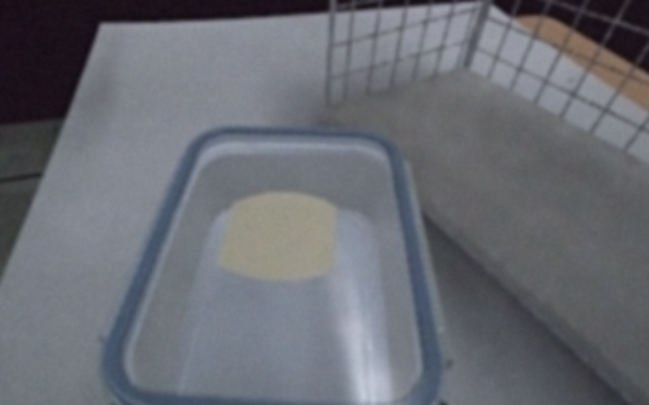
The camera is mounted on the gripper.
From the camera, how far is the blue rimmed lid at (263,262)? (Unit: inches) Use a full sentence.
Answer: The blue rimmed lid at (263,262) has a depth from the camera of 4.5 in.
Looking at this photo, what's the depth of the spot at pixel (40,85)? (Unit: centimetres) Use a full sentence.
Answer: The spot at pixel (40,85) lies at roughly 111.9 cm from the camera.
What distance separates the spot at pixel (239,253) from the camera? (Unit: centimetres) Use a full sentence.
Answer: The z-distance from the camera to the spot at pixel (239,253) is 11.7 cm.
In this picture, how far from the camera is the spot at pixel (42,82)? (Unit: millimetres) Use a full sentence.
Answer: Seen from the camera, the spot at pixel (42,82) lies at a depth of 1113 mm.
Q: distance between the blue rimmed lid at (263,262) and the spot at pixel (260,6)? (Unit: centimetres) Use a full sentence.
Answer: As the crow flies, the blue rimmed lid at (263,262) to the spot at pixel (260,6) is 119.3 cm.
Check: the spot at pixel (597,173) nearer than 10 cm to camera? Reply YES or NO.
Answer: NO
